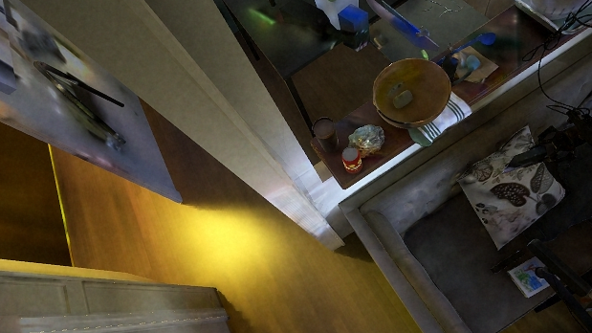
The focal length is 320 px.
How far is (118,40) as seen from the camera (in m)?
0.462

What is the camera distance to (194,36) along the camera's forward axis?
1.822 ft

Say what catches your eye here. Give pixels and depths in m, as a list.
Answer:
- flat paper bag (488, 64): 1.254 m
- wooden bowl (395, 100): 1.255 m
- crumpled plastic bag (370, 143): 1.208 m
- patterned pillow (486, 193): 1.468 m
- black tumbler (327, 124): 1.188 m

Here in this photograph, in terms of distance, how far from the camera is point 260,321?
2190 mm

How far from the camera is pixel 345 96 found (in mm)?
2677

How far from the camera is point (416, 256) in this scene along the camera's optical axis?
1.654 metres

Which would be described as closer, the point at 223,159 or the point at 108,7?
the point at 108,7

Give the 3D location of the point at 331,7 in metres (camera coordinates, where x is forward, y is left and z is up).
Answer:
(1.588, -0.175, 0.782)

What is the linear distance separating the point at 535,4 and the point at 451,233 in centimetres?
105.3

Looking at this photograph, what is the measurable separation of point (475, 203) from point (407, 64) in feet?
2.491

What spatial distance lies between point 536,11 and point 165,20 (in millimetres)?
1388

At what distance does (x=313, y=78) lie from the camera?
2834 mm

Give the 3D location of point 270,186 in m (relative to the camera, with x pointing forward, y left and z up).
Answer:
(1.028, 0.082, -0.063)

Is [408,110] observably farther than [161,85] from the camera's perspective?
Yes

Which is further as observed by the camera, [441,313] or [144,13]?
[441,313]

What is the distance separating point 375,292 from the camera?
6.764 feet

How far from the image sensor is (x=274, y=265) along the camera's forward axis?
90.77 inches

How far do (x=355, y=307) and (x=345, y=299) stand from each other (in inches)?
2.93
